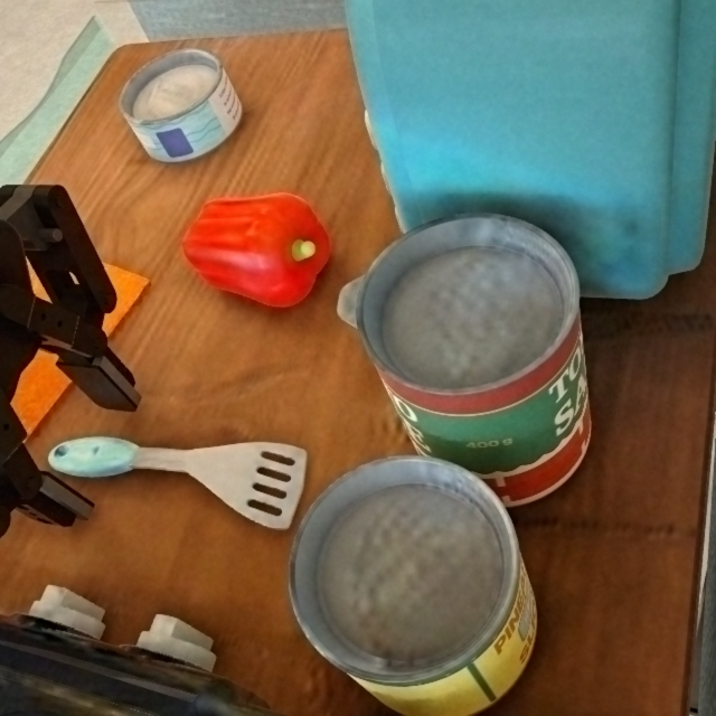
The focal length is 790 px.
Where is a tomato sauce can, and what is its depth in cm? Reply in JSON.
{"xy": [502, 311], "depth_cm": 24.8}
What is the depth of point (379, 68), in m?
0.243
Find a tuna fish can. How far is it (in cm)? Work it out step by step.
Position in the image: (180, 104)
Edges: (133, 130), (230, 82)
Apparent size = sqrt((230 - 133)^2 + (130 - 82)^2) = 108 px
Physical size: about 6.3 cm
Depth = focal length * physical size / apparent size = 790 * 6.3 / 108 = 46.1 cm
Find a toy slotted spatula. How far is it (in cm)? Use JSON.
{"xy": [232, 482], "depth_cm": 31.8}
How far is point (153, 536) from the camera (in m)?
0.326
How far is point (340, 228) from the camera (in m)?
0.397
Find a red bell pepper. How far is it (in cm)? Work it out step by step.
Position in the image: (245, 261)
Edges: (195, 221), (324, 264)
Apparent size = sqrt((324 - 195)^2 + (264 - 221)^2) = 136 px
Physical size: about 6.4 cm
Depth = focal length * physical size / apparent size = 790 * 6.4 / 136 = 37.2 cm
